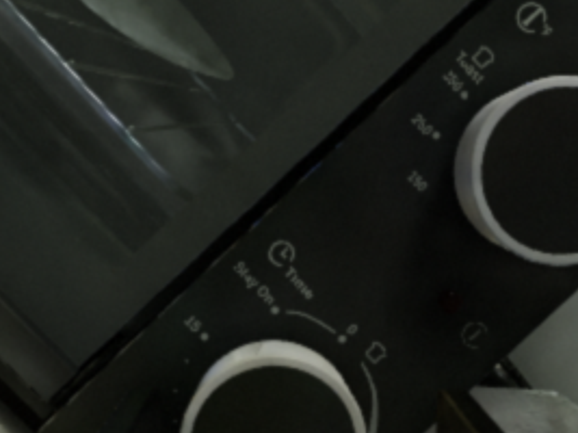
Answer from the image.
What's the camera depth reading for point column 319, row 271? 13.9 centimetres
Which is at less depth: point column 494, row 150 or point column 9, row 334? point column 494, row 150
What's the distance to point column 74, row 403 from the camera position? 13.9 centimetres
For this image, is point column 314, row 161 less than 32 centimetres away from the camera? Answer yes or no. yes
Point column 494, row 150 to point column 314, row 161, how far? 4.5 centimetres
Could you work out the distance between point column 94, row 392 and point column 74, row 403? 0.6 centimetres
Checking: how far is point column 94, row 392 from my camera right now? 13.9 centimetres
